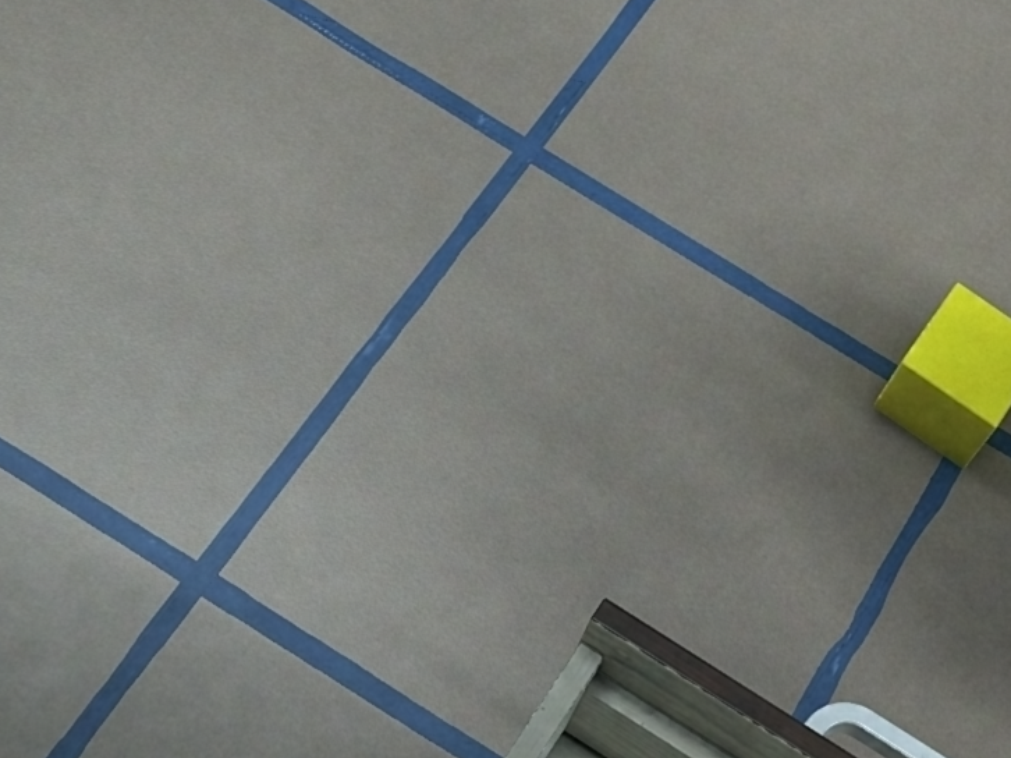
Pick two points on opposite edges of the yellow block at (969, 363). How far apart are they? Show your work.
Actual size: about 6.7 cm
Endpoints: (919, 437), (1004, 314)
Size in pixels = sqrt((1004 - 919)^2 + (437 - 314)^2) = 150 px
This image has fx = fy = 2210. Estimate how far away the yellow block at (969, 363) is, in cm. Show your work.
Distance from the camera = focal length * actual size / size in pixels = 2210 * 6.7 / 150 = 98.7 cm
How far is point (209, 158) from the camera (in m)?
0.963
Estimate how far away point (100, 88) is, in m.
0.966
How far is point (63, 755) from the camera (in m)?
0.833
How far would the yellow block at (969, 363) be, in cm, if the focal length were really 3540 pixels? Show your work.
Distance from the camera = focal length * actual size / size in pixels = 3540 * 6.7 / 150 = 158.1 cm
